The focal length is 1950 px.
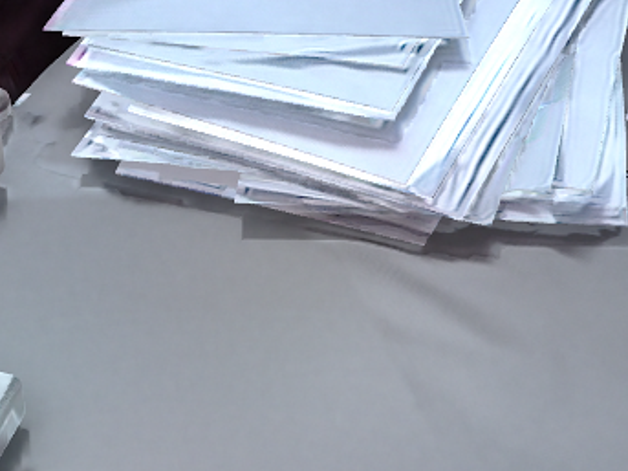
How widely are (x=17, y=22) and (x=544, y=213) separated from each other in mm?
241

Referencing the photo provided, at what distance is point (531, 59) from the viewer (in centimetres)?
76.9

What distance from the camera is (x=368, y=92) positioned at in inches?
28.73

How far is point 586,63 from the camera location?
773mm

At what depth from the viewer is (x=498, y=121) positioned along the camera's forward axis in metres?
0.740

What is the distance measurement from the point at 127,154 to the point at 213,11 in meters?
0.071

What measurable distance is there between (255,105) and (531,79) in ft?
0.360

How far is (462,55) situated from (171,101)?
11.7cm

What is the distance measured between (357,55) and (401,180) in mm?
65

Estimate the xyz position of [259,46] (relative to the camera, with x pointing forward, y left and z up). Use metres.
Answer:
(0.753, 0.021, 0.073)

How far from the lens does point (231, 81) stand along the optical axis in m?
0.740

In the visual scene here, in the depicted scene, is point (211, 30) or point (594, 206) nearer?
point (594, 206)

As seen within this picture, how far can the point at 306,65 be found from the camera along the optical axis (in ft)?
2.441

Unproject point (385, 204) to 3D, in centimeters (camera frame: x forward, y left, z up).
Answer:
(71.2, -2.6, 1.1)

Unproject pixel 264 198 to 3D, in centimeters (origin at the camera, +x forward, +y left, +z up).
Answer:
(71.4, 1.8, 1.3)

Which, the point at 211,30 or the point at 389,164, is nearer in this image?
the point at 389,164

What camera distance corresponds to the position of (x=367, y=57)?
0.746 metres

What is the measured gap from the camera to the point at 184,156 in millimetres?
732

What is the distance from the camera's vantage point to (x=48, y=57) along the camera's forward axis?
812 mm

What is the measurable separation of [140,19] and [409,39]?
4.16 inches
